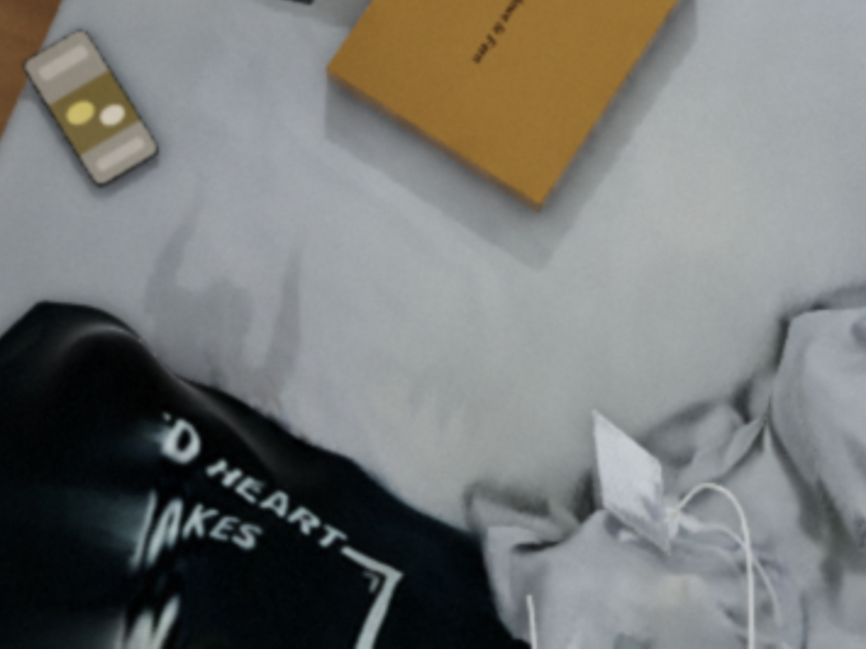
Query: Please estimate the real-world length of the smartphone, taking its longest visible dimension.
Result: 15 cm.
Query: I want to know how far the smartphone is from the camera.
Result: 449 cm.
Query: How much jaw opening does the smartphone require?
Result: 8 cm.
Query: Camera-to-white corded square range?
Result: 439 cm.
